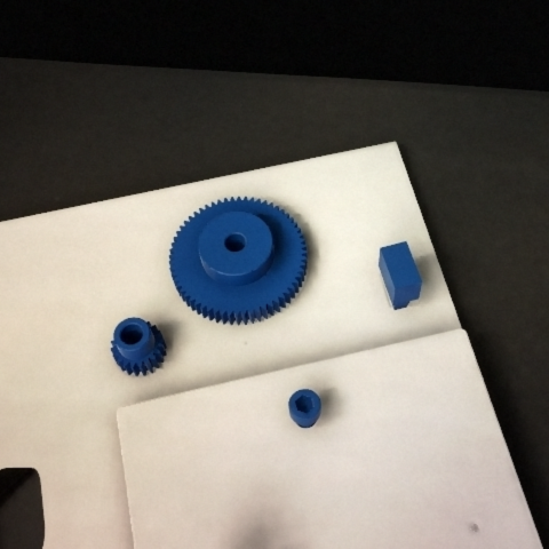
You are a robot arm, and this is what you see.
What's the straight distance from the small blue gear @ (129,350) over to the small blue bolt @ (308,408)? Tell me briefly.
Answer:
Close to 7.9 centimeters.
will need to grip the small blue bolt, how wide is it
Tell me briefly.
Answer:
Roughly 1.3 centimeters.
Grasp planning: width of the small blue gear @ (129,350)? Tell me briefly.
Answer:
Probably around 2.3 centimeters.
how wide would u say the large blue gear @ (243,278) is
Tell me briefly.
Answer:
6.2 centimeters, roughly.
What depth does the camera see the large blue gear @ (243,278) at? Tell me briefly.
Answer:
It's roughly 37.4 centimeters from the lens.
